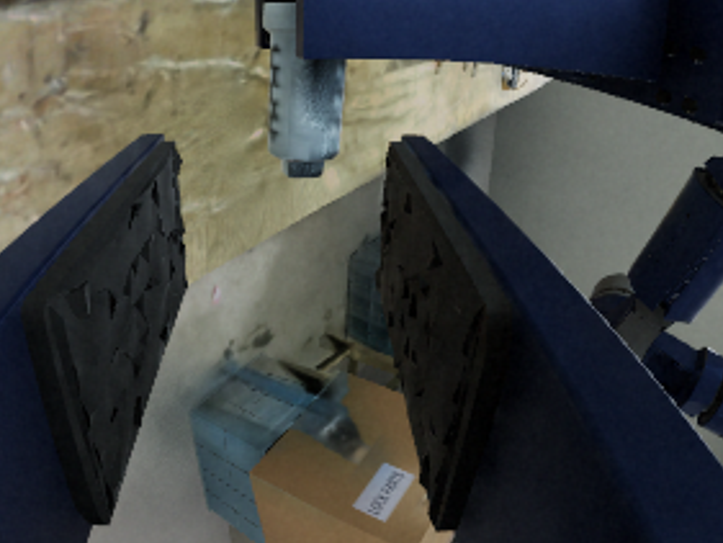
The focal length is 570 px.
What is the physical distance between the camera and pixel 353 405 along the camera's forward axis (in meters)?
1.701

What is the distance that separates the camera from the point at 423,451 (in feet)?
0.189

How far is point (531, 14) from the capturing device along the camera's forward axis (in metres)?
0.101

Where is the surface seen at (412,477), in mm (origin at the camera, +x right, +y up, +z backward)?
(145, -550, -1468)

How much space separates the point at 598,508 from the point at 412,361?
0.121 feet

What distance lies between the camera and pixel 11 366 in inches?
1.36

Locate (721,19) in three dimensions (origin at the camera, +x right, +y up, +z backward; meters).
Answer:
(0.079, 0.055, -0.100)

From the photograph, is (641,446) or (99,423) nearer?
(641,446)

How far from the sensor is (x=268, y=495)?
1.487 meters

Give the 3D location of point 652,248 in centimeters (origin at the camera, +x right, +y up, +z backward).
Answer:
(19.2, 1.7, -34.5)

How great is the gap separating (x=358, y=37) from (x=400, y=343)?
0.052 metres

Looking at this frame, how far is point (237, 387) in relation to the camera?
180.6cm

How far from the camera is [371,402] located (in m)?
1.710

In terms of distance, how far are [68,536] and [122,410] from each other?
15 millimetres

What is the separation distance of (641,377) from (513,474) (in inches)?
0.47

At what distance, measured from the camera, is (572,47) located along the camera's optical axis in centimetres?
10.7

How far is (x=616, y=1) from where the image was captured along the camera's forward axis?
10.6 centimetres

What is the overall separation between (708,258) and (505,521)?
1.113ft

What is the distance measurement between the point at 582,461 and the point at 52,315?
3.7 centimetres
